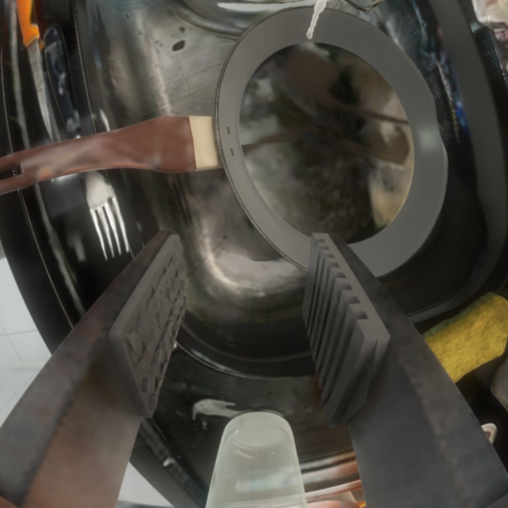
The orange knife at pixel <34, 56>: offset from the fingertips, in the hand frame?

To get to the orange knife at pixel <34, 56>: 15.6 cm to the left, 11.0 cm up and 11.1 cm forward.

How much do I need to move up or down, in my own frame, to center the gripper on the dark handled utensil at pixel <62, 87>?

A correction of 7.6 cm up.

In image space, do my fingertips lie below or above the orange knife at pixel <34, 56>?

In the 2D image, the fingertips are below the orange knife at pixel <34, 56>.

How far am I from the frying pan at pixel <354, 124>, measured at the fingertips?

roughly 25.5 cm

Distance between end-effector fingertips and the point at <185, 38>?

33.1 cm in a straight line.

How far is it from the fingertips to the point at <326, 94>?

The point at <326, 94> is 24.6 cm away.

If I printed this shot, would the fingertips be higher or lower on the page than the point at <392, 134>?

In the shot, the fingertips appear lower than the point at <392, 134>.

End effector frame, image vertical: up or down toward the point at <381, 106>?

It's up.

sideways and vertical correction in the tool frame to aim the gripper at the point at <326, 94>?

To center the point at <326, 94> on the tool axis, the gripper moves 7.6 cm to the right and 7.5 cm up.

